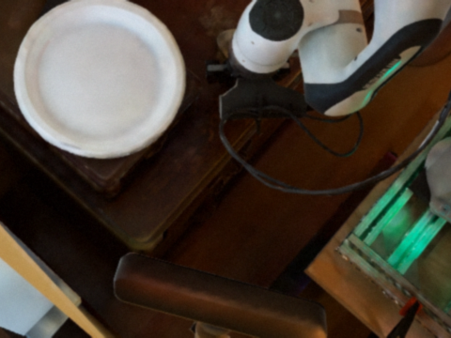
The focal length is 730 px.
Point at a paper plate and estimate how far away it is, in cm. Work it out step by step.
Pixel: (122, 90)
Opposite edges: (14, 78), (186, 78)
Apparent size = 186 - 14 = 172 px
Real size: about 26.2 cm
Distance from the camera = focal length * real size / apparent size = 730 * 26.2 / 172 = 111.2 cm
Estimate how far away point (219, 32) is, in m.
1.341
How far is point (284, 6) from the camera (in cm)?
94.1
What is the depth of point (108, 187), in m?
1.129
